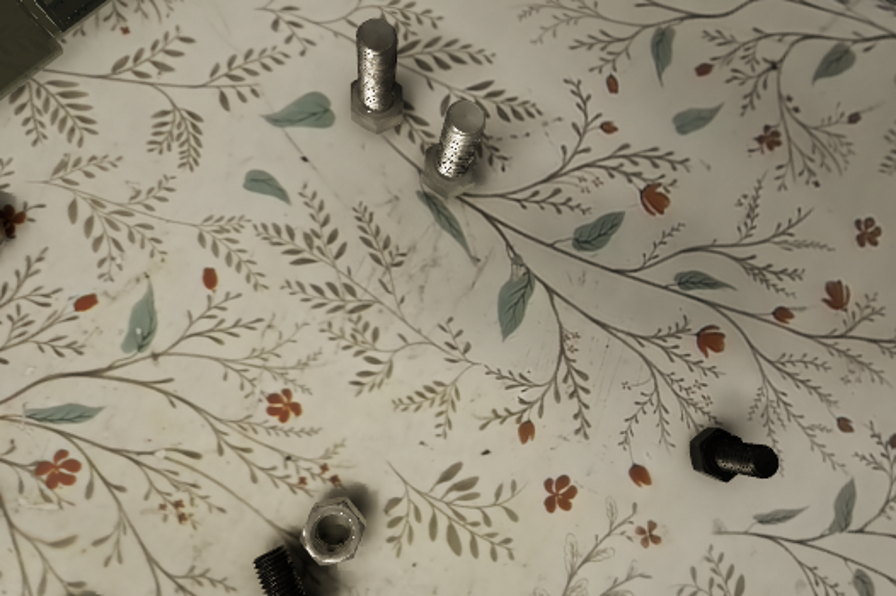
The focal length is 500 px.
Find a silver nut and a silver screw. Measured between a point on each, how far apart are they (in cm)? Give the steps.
Silver nut: at (321, 511), depth ≈ 19.9 cm
Silver screw: at (368, 104), depth ≈ 21.9 cm
Difference across the image ≈ 17.3 cm
Depth difference = 21.9 − 19.9 = 2.0 cm
Total distance = √(difference across the image² + depth difference²) = √(17.3² + 2.0²) = 17.4 cm
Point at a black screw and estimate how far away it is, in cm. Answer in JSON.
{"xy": [273, 574], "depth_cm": 19.2}
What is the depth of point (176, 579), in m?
0.202
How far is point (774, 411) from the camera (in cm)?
24.3
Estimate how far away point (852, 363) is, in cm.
25.1
